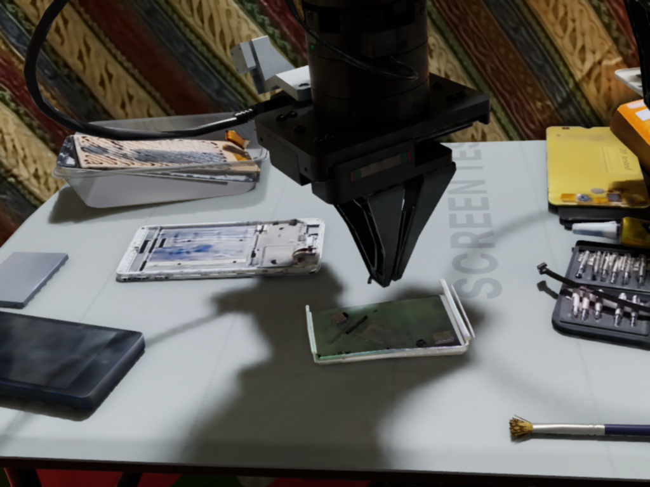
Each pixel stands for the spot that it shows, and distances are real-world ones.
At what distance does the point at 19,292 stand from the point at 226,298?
5.34 inches

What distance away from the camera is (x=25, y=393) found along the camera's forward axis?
0.401 metres

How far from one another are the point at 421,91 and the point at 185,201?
291mm

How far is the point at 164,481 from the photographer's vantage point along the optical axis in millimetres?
633

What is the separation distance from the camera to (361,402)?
1.267ft

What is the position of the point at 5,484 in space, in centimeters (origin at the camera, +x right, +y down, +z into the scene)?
(-26.6, 20.1, 64.5)

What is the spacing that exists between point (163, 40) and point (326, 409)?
1.312 ft

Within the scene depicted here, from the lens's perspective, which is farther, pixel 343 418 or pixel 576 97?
pixel 576 97

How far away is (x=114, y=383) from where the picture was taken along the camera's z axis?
41.5 cm

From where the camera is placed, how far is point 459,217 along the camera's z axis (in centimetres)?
54.6

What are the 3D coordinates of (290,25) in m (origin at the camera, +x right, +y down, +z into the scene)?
(-0.029, -0.180, 0.639)

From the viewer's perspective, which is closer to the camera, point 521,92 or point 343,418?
point 343,418

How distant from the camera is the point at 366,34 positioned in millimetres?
328

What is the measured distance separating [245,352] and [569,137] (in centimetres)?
35.1

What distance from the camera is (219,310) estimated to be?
468 mm

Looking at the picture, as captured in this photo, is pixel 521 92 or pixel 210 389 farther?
pixel 521 92

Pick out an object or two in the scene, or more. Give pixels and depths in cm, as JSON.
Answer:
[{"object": "shallow tray", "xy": [410, 321], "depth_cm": 43.9}, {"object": "black phone", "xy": [40, 343], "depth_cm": 43.2}, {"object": "small brush", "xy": [570, 428], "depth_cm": 35.2}, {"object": "grey battery", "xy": [27, 278], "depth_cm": 51.0}]

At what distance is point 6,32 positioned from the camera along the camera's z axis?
653 millimetres
